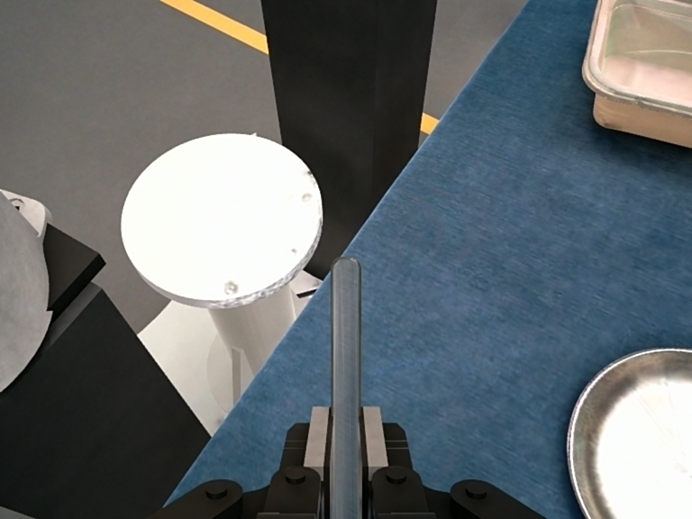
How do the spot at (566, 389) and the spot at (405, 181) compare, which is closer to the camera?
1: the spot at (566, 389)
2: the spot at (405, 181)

1

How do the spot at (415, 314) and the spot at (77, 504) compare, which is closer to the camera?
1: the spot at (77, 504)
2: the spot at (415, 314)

2

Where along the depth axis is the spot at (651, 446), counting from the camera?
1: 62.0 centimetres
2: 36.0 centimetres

2

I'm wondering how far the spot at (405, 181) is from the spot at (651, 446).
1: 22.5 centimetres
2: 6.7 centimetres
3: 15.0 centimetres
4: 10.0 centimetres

1

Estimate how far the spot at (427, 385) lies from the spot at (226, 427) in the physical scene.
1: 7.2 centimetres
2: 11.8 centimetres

2

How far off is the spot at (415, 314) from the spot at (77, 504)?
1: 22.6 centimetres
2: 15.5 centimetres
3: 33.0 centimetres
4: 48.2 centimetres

3

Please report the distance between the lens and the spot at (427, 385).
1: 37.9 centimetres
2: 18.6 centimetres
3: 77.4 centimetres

1

